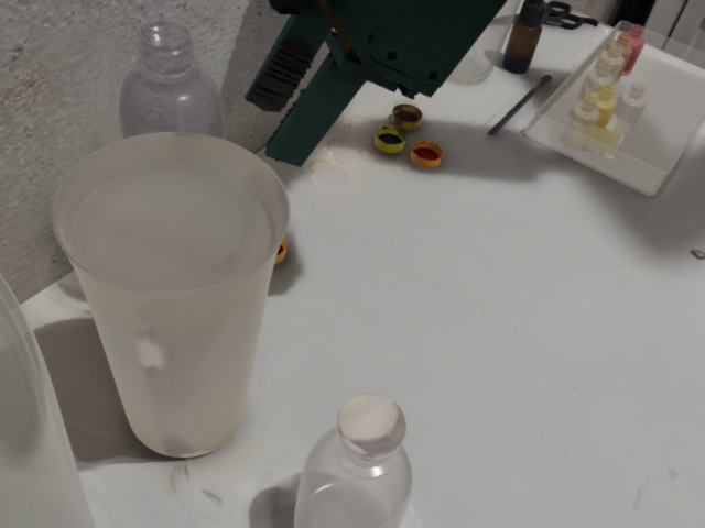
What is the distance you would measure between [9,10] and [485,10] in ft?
0.72

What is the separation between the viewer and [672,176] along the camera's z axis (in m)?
0.64

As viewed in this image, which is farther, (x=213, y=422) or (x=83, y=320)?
(x=83, y=320)

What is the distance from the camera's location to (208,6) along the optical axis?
44.1cm

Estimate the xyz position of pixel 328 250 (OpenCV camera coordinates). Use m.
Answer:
(-0.017, -0.010, 0.527)

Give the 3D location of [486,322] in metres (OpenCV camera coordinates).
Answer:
(0.093, 0.041, 0.499)

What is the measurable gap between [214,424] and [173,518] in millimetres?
55

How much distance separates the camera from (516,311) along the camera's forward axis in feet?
1.67

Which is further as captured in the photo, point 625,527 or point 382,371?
point 382,371

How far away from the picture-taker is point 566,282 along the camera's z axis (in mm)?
535

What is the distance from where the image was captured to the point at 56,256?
462 millimetres

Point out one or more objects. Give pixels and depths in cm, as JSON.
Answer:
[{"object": "tall frosted container", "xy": [148, 262], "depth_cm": 30.2}]

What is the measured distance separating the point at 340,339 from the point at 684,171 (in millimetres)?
379

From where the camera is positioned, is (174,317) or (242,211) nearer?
(174,317)

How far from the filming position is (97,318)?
0.32 m

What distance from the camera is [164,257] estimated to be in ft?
1.00

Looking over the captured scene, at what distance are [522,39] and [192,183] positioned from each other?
465 mm

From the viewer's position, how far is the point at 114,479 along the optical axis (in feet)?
1.28
